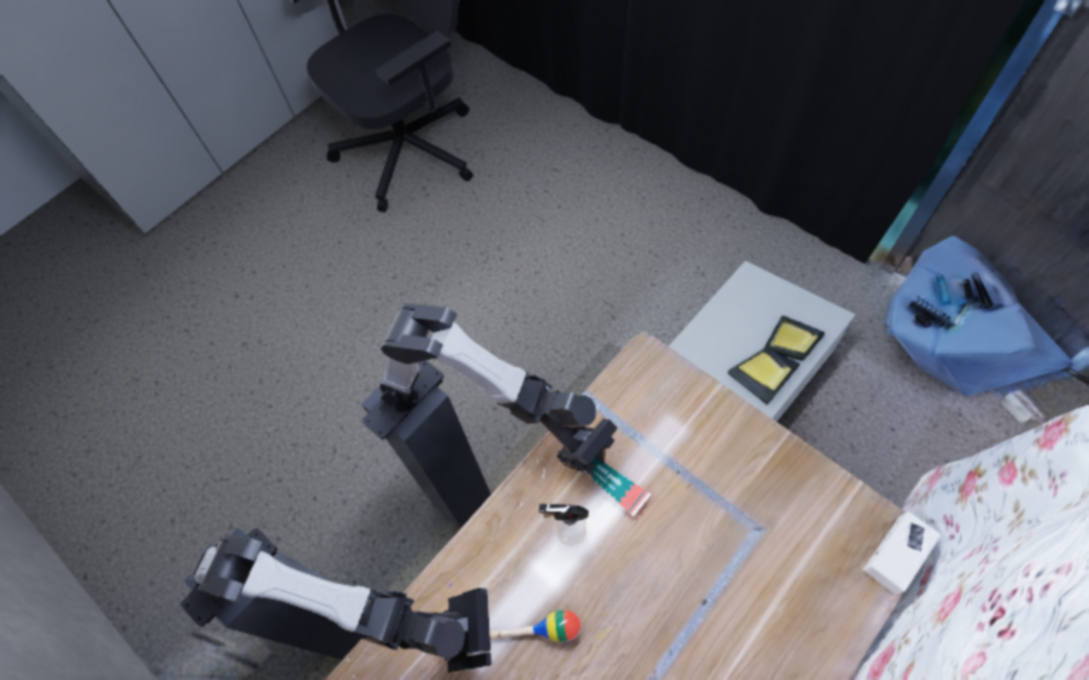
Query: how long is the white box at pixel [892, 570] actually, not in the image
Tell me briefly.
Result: About 0.5 feet.
